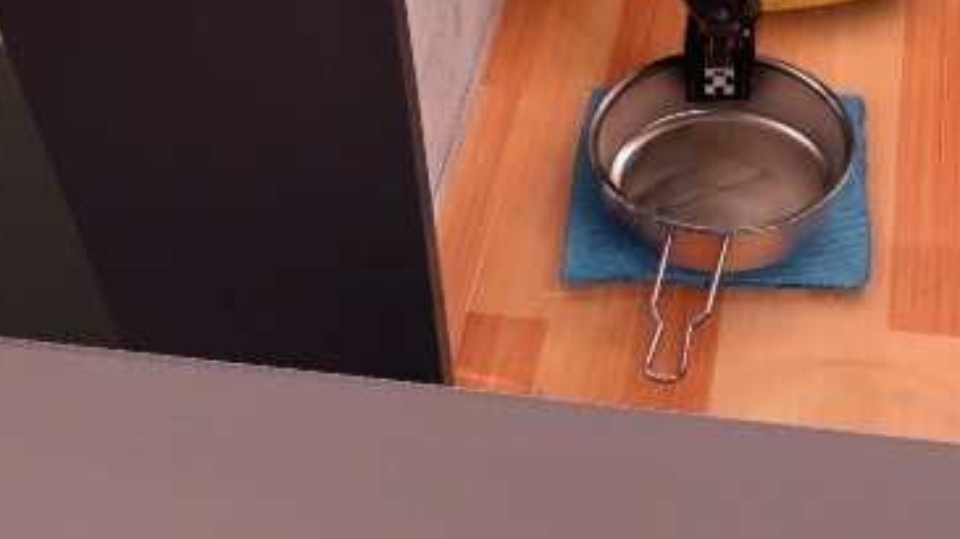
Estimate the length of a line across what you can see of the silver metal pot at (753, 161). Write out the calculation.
Real size ≈ 8.4 cm
Opposite edges: (623, 231), (849, 174)
Size in pixels = sqrt((849 - 623)^2 + (231 - 174)^2) = 233 px
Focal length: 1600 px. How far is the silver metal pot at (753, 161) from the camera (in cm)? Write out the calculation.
Depth = focal length * real size / size in pixels = 1600 * 8.4 / 233 = 57.7 cm
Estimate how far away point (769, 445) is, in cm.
25.0
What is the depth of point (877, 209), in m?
0.61
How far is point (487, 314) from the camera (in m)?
0.57
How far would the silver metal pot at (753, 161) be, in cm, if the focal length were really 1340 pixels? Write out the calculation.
Depth = focal length * real size / size in pixels = 1340 * 8.4 / 233 = 48.3 cm
